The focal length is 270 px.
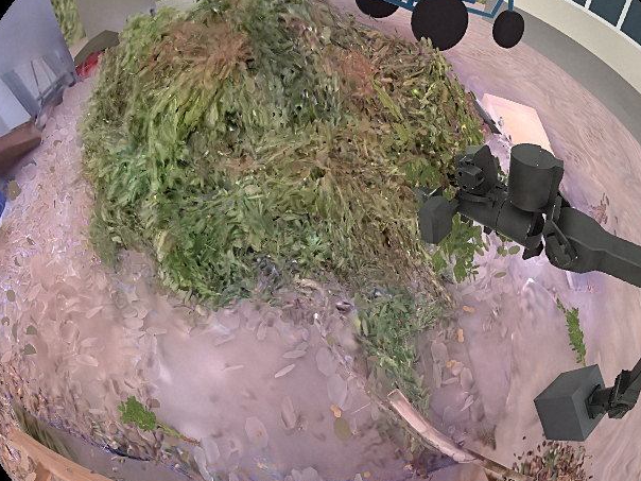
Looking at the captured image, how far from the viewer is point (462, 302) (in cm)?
61.7

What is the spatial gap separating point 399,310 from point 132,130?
30.09 inches

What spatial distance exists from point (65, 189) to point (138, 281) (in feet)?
2.292

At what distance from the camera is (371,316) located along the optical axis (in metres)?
0.576

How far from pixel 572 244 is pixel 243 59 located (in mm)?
617

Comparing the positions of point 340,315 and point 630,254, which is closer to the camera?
point 630,254

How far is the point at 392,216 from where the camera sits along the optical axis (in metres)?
0.540

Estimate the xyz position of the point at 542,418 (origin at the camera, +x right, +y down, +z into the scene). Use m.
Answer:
(0.572, 0.462, 0.425)

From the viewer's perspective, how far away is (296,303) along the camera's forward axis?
62.4 centimetres

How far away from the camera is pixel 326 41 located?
51.1cm

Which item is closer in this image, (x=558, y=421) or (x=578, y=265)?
(x=578, y=265)

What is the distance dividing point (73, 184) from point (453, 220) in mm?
1280

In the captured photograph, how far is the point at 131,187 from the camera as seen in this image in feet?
1.736

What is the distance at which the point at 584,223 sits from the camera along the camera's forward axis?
22.0 cm

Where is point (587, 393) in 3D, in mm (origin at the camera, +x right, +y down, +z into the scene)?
(618, 356, 337)

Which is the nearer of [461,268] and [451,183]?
[451,183]

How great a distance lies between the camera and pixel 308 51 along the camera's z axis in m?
0.442
